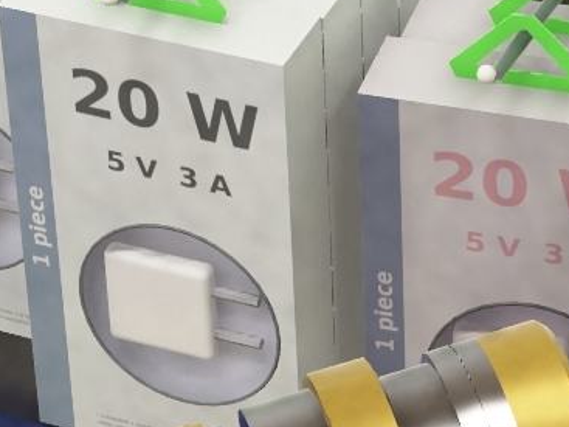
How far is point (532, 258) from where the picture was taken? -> About 45 inches.
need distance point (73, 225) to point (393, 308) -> About 4 inches.
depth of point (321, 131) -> About 45 inches.
